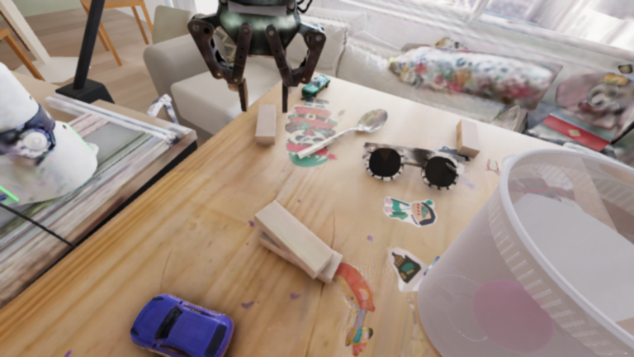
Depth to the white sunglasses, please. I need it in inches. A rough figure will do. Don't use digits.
Twelve inches
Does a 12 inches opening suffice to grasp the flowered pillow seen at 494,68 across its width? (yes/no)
Yes
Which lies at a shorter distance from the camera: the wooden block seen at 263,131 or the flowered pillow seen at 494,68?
The wooden block
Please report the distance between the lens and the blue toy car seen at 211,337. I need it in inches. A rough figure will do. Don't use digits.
Six inches
